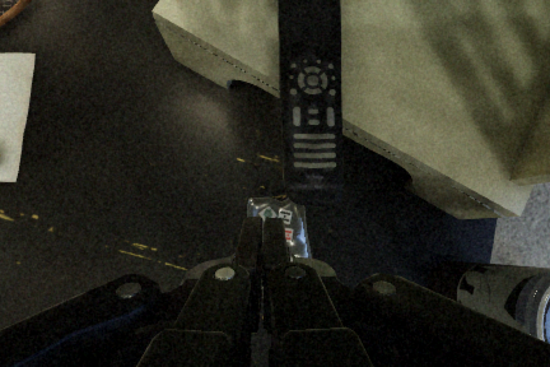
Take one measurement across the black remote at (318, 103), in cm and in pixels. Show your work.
Actual size ≈ 5.5 cm
Endpoints: (280, 104), (342, 103)
Size in pixels = √((342 − 280)² + (104 − 103)²) = 62 px
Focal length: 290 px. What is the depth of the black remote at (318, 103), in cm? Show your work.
Depth = focal length × actual size ÷ size in pixels = 290 × 5.5 ÷ 62 = 25.7 cm
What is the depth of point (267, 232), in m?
0.095
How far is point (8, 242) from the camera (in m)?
0.340
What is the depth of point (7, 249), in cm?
33.9
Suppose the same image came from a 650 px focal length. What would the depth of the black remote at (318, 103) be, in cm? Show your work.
Depth = focal length × actual size ÷ size in pixels = 650 × 5.5 ÷ 62 = 57.7 cm
